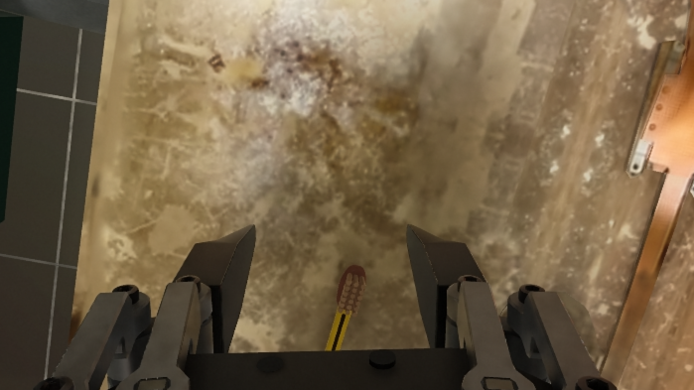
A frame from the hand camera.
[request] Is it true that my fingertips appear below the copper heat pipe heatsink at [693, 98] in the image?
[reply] Yes
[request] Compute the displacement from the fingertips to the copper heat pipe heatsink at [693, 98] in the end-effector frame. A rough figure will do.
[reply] Right by 0.15 metres, up by 0.04 metres, forward by 0.05 metres
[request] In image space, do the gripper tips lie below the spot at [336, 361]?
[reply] No
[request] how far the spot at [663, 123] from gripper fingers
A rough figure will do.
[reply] 0.15 metres
